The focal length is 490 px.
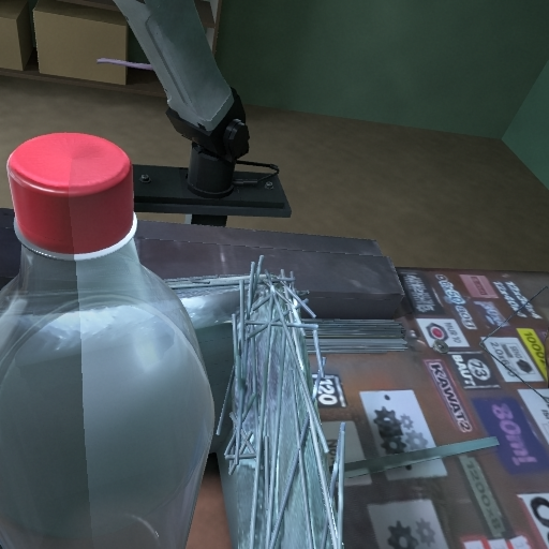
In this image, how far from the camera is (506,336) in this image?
24.18 inches

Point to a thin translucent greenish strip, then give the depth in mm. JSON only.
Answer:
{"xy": [396, 461], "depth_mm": 451}

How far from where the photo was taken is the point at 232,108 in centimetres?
57.2

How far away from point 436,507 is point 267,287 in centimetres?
31.2

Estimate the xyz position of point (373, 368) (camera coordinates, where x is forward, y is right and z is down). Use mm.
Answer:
(529, 108, 102)

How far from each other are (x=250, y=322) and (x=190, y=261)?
0.295m

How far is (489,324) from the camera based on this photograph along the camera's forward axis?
24.54 inches

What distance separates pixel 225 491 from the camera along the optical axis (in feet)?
1.282

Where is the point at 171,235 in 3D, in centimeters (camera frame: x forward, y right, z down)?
(54.2, -11.5, -4.4)

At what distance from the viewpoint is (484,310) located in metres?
0.641

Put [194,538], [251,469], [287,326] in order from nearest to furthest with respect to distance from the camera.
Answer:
1. [251,469]
2. [287,326]
3. [194,538]

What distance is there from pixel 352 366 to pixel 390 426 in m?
0.074

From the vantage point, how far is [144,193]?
0.641 m

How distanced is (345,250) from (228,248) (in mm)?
149

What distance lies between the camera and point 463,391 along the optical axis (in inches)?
20.98

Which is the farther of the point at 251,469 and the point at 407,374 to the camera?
the point at 407,374

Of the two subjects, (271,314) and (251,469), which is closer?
(251,469)

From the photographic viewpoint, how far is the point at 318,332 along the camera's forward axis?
54.1 cm
